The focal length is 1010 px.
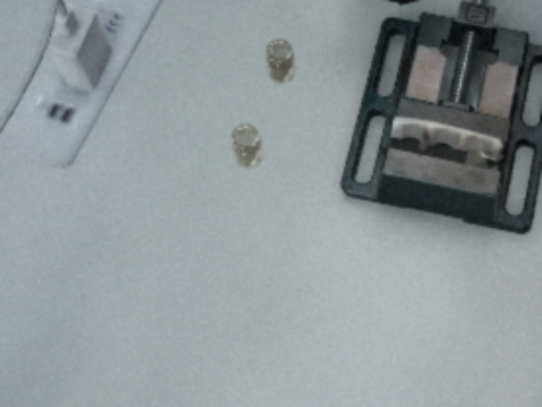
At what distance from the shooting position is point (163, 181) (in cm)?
72.2

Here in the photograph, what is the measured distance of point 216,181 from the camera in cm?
71.9

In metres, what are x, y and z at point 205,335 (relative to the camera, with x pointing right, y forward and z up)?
(-0.043, 0.672, -0.088)

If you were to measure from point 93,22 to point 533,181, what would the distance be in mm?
326

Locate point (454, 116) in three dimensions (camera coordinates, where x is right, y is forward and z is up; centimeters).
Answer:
(12.4, 67.7, 5.9)

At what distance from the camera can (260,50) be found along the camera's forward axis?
30.05 inches

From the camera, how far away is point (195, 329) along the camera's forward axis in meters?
0.674

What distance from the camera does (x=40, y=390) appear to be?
0.664 meters

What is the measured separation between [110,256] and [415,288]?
0.687 ft

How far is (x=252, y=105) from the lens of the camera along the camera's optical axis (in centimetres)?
74.4

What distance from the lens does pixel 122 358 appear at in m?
0.669

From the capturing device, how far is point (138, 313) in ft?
2.236

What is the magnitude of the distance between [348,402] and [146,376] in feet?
0.437
